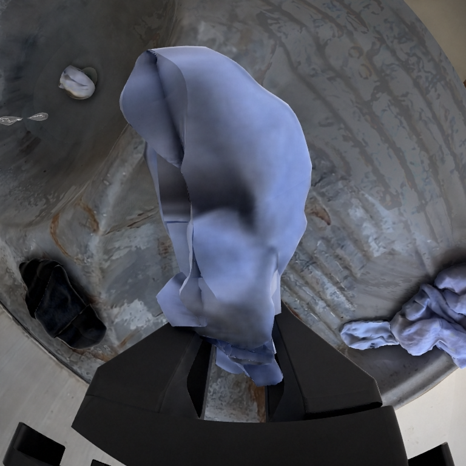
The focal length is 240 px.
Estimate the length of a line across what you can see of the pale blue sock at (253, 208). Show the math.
Physical size ~ 3.9 cm
Edge pixels: (163, 226), (306, 199)
Size in the image = sqrt((306 - 163)**2 + (226 - 199)**2) = 146 px
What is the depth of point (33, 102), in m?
0.333
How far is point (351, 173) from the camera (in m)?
0.237
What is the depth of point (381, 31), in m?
0.128
